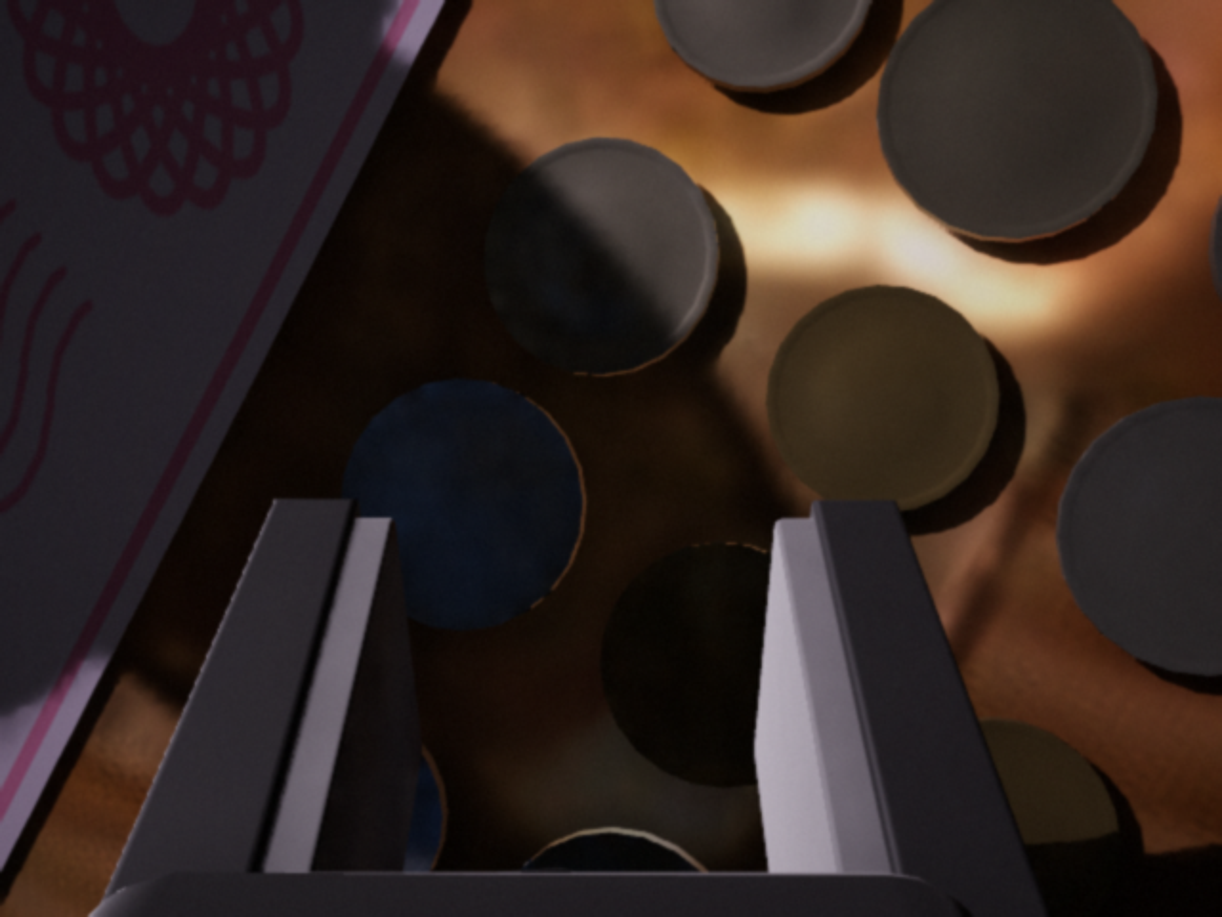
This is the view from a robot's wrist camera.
I'm about to grab the coin located at 600,276. How wide is it?
25 millimeters

Depth of the coin located at 600,276 from the viewer?
a. 493 millimeters
b. 134 millimeters
c. 70 millimeters
d. 257 millimeters
b

